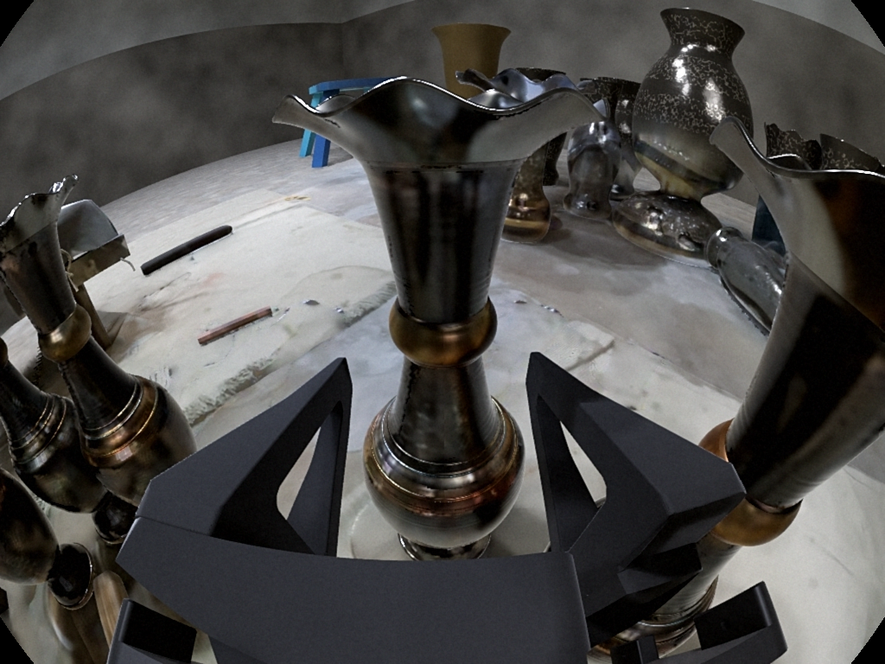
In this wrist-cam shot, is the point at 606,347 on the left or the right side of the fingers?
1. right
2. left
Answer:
1.
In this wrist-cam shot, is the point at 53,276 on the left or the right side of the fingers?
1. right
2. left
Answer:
2.
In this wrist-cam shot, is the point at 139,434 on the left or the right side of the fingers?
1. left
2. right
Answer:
1.
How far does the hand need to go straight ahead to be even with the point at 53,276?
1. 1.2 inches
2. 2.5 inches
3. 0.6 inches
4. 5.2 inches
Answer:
1.
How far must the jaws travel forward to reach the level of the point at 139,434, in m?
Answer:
0.019 meters
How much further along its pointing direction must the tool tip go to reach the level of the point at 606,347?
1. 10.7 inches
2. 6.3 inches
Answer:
1.
